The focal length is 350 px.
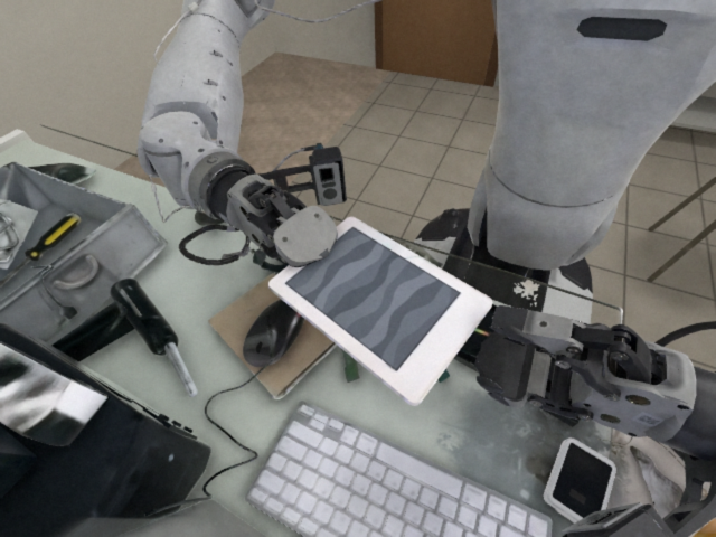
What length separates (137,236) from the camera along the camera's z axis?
1.851 feet

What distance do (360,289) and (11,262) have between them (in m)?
0.633

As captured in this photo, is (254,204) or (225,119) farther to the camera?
(225,119)

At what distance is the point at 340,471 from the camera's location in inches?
14.75

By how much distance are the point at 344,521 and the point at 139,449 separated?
200mm

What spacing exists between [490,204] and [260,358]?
18.13 inches

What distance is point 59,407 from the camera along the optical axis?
0.250 m

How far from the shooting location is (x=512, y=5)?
36.0cm

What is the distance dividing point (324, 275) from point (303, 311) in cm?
4.0

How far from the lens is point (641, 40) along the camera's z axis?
1.090ft

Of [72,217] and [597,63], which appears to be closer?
[597,63]

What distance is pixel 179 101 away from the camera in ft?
1.410

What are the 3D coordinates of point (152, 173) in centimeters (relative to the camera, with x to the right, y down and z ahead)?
(-25.3, -11.6, 43.6)

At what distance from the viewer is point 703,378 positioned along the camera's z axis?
225 millimetres

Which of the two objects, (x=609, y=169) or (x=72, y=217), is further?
(x=72, y=217)

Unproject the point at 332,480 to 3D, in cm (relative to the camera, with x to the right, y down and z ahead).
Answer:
(-2.6, 22.1, 36.9)

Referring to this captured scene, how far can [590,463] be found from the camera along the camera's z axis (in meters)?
0.364

